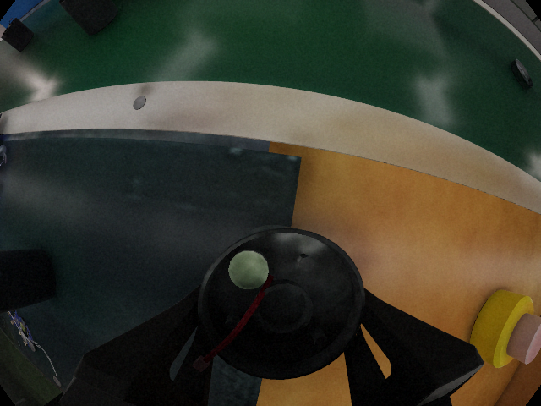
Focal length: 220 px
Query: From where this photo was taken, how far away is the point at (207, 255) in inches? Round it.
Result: Roughly 6 inches
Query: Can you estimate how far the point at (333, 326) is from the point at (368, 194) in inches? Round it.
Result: Roughly 4 inches
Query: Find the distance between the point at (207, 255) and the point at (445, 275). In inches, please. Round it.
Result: Roughly 8 inches
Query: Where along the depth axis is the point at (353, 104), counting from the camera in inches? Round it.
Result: Roughly 6 inches
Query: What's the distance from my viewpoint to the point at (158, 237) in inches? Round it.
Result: Roughly 6 inches
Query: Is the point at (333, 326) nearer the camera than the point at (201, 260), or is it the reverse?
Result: The point at (333, 326)
